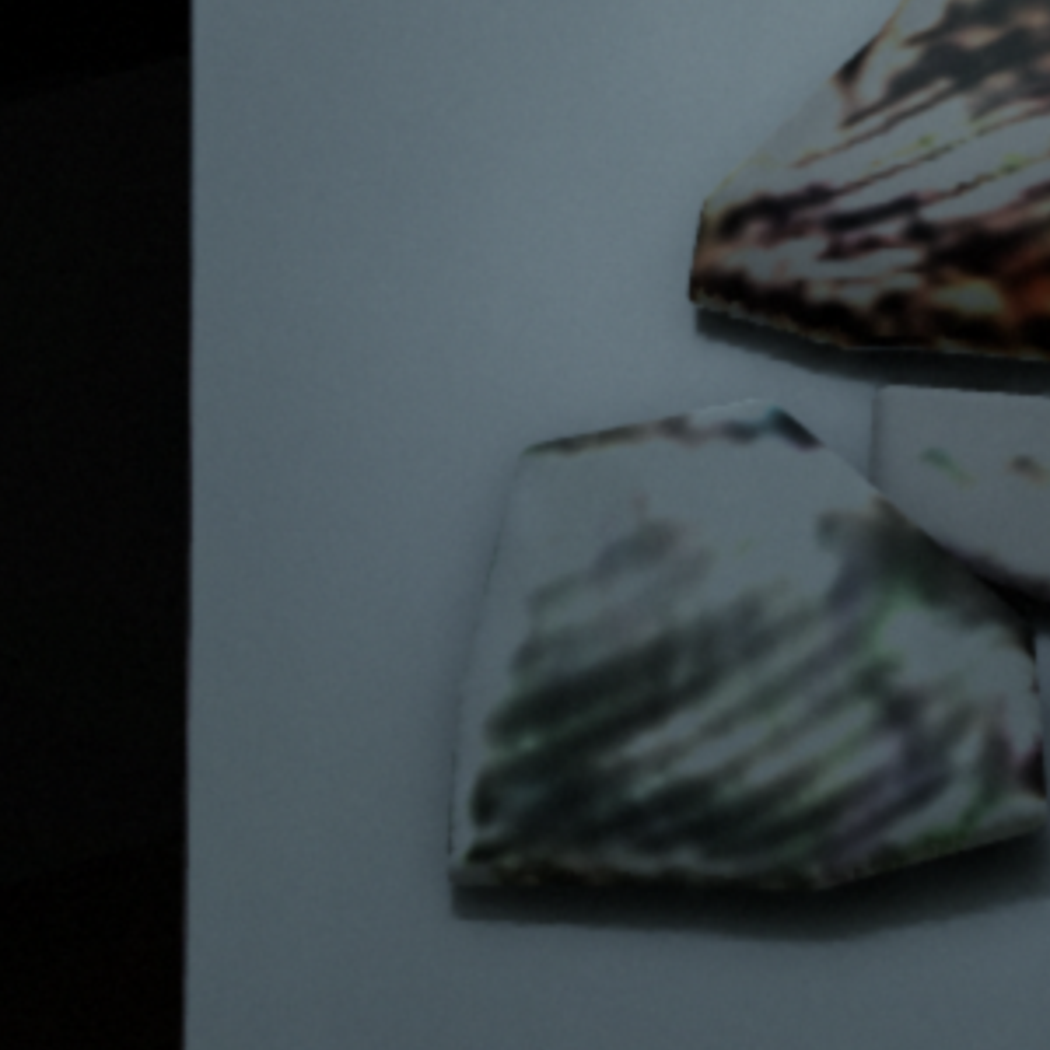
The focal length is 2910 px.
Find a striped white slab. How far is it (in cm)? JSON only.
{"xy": [834, 726], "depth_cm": 54.3}
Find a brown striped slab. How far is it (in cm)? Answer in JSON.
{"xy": [1034, 103], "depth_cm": 65.4}
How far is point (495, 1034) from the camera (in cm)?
52.0
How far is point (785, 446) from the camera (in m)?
0.597
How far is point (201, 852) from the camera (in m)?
0.561
